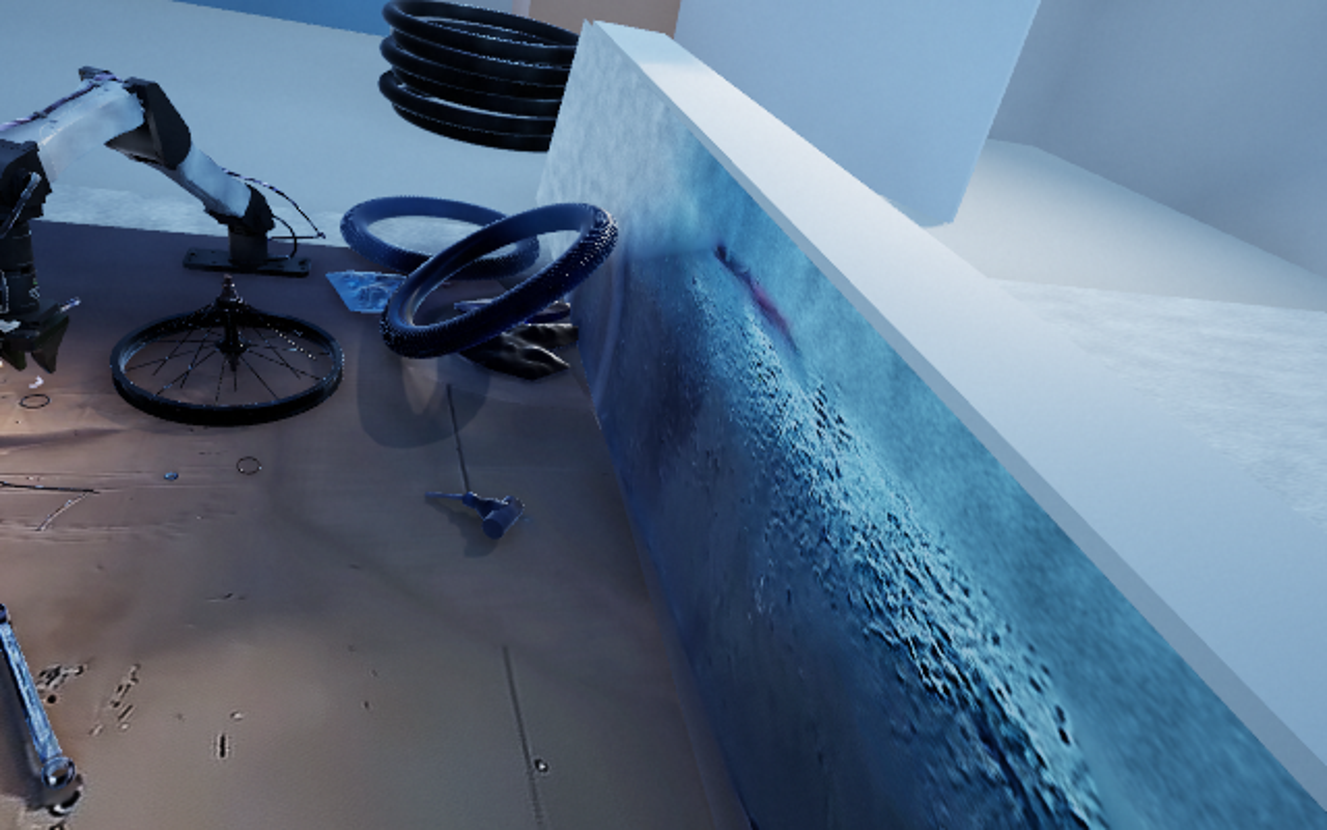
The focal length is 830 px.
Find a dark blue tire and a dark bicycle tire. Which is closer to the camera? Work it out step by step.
Dark blue tire: at (407, 260), depth ≈ 156.3 cm
Dark bicycle tire: at (413, 345), depth ≈ 123.6 cm
Compare the depths: 123.6 < 156.3
Closer to the camera: dark bicycle tire
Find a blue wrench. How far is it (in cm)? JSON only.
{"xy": [44, 735], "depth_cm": 67.5}
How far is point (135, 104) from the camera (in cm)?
107.1
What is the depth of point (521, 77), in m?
2.35
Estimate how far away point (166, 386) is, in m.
1.09
